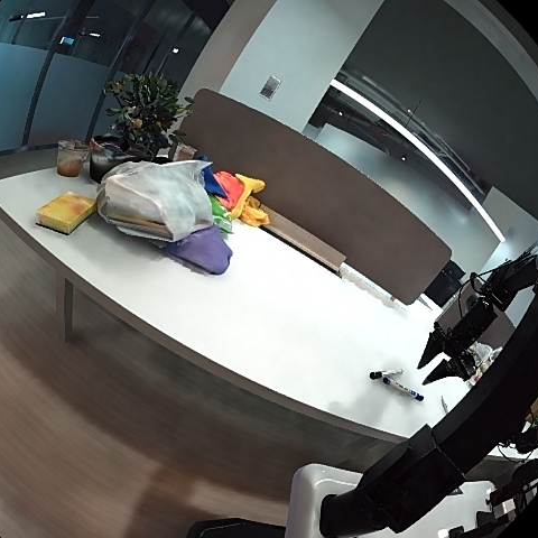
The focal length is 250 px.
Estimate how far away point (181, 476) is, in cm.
67.1
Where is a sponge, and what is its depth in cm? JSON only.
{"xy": [67, 205], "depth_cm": 34.6}
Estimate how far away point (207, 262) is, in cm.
43.6
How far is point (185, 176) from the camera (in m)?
0.42
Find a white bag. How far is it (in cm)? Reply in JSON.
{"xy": [136, 204], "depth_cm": 34.2}
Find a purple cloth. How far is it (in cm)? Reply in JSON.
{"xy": [210, 252], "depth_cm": 43.8}
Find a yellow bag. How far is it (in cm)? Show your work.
Pixel: (244, 214)
Endpoints: (248, 225), (256, 179)
Size in pixels = √((256 − 248)² + (225 − 179)²) = 47 px
Real size ≈ 14.6 cm
Distance = focal length × real size / size in pixels = 250 × 14.6 / 47 = 77.7 cm
